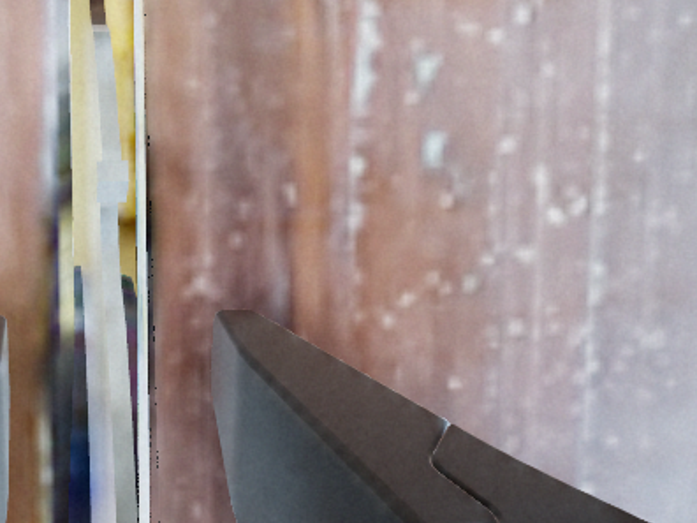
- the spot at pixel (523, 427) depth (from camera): 5.3 inches.
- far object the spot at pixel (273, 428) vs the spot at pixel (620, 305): The spot at pixel (620, 305).
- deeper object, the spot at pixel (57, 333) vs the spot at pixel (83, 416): The spot at pixel (83, 416).
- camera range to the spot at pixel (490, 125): 5.0 inches.
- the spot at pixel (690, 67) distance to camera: 5.2 inches.
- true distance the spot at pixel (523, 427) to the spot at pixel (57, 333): 2.3 inches.
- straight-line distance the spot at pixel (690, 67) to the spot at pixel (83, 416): 4.9 inches.
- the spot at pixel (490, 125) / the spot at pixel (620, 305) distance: 1.1 inches.
